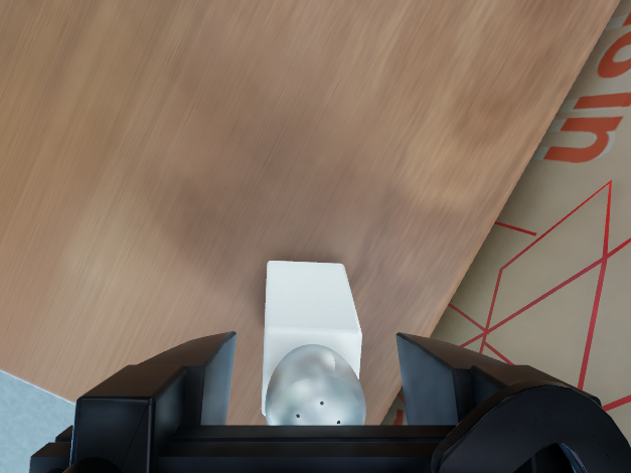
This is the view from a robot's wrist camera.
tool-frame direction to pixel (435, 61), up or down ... up
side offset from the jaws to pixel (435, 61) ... right 5 cm
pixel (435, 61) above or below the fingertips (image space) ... above
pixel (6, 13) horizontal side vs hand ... left
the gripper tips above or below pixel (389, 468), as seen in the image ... above
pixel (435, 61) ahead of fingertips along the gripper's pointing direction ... 2 cm
